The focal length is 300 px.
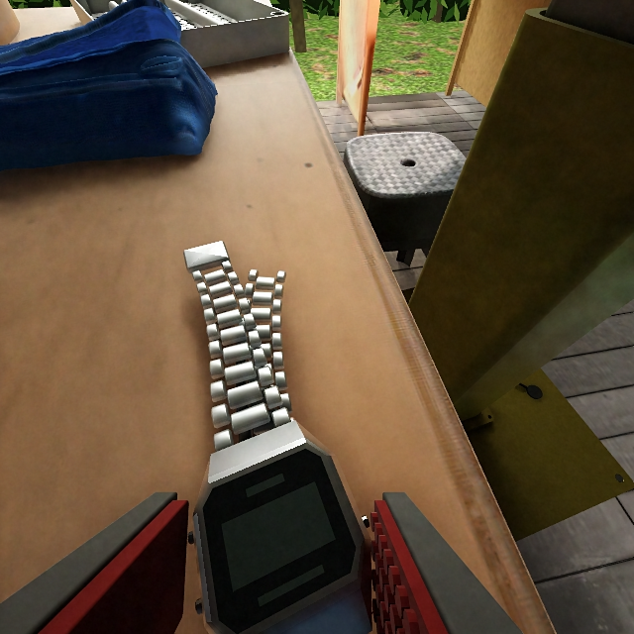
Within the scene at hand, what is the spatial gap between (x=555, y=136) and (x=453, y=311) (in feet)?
0.58

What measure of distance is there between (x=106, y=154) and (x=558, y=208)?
0.28 metres

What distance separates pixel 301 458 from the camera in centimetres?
6.6

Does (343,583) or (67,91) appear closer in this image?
(343,583)

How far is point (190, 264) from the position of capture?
11.6 centimetres

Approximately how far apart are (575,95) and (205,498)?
0.26 meters

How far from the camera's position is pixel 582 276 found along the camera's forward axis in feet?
0.67

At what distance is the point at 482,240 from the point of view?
266mm

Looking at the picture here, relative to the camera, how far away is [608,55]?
0.15 meters

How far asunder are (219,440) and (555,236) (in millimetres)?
241

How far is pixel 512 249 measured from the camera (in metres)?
0.24

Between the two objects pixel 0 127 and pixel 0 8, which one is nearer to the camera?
pixel 0 127

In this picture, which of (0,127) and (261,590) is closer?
(261,590)

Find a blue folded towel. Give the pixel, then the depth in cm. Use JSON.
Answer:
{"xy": [124, 93], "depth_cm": 17.5}

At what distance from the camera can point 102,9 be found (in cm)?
40.7

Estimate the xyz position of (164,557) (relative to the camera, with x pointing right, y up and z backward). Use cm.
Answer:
(-2.6, -4.1, -5.2)

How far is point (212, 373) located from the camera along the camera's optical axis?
87 mm

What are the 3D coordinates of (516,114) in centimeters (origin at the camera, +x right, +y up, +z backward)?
(13.7, 13.9, -20.9)

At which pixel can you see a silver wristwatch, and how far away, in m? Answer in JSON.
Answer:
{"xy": [290, 521], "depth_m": 0.059}
